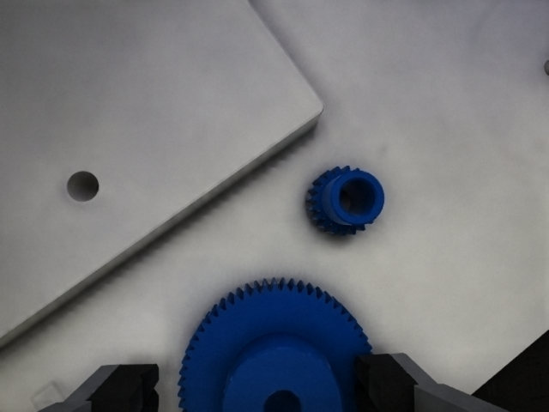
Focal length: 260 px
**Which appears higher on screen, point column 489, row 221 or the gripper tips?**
point column 489, row 221

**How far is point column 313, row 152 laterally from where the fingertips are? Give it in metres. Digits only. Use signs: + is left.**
-0.020

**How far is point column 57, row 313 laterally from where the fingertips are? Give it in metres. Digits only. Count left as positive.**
0.068

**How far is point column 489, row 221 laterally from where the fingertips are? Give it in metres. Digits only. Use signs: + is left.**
-0.085

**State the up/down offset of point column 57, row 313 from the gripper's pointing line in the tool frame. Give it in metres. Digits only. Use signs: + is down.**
-0.017

